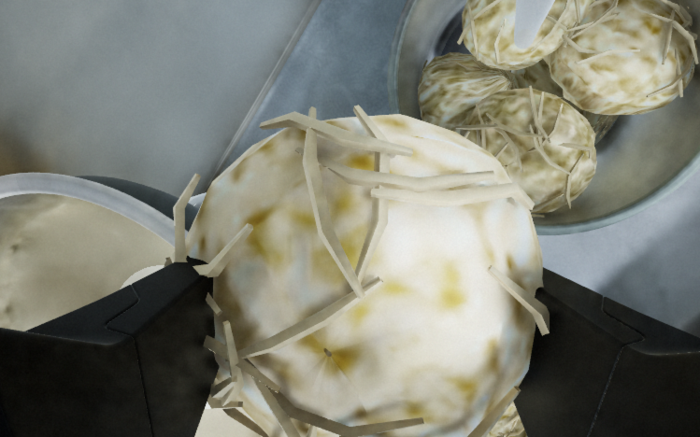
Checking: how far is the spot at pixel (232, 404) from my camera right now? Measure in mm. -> Roughly 90 mm.
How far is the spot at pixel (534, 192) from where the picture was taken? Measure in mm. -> Somewhere near 256 mm.
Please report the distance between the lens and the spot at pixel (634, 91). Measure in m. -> About 0.232 m.
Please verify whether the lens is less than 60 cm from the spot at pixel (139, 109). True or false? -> True.
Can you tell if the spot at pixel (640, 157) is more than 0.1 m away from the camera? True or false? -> True.
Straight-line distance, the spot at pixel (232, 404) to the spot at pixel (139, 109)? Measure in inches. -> Roughly 10.2 in in a straight line.
